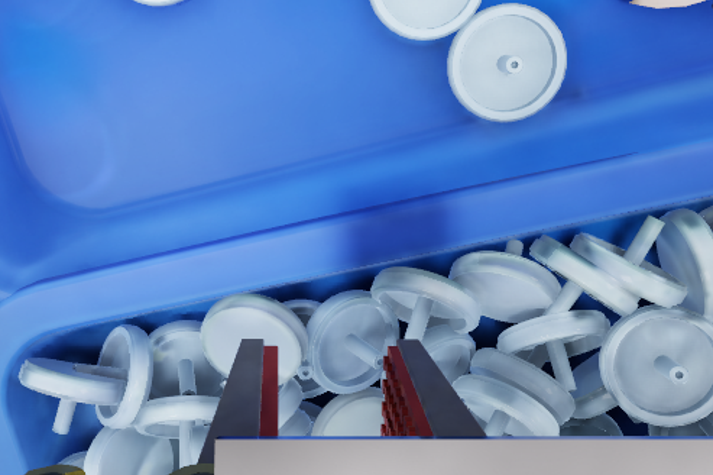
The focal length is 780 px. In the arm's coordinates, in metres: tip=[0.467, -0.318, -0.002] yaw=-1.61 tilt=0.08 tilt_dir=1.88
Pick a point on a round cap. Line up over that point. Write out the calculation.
Round cap: at (667, 346)
Where the gripper would land: (333, 276)
Gap right in the picture ≈ 0.089 m
Gap up in the picture ≈ -0.008 m
Picture right, in the arm's axes = (cos(yaw), sin(yaw)) = (cos(-1.61), sin(-1.61)) = (-0.039, -0.999)
Picture up, in the arm's axes = (-sin(yaw), cos(yaw)) = (0.999, -0.039)
Move = gap right × picture right + gap up × picture up = 0.089 × (-0.039, -0.999) + (-0.008) × (0.999, -0.039) = (-0.011, -0.089) m
Goal = tip + move = (0.467, -0.318) + (-0.011, -0.089) = (0.456, -0.407) m
Length of the move = √((-0.011)² + (-0.089)²) = 0.090 m
Lined up before the move (within 0.02 m)? 0.090 ≥ 0.02, so no
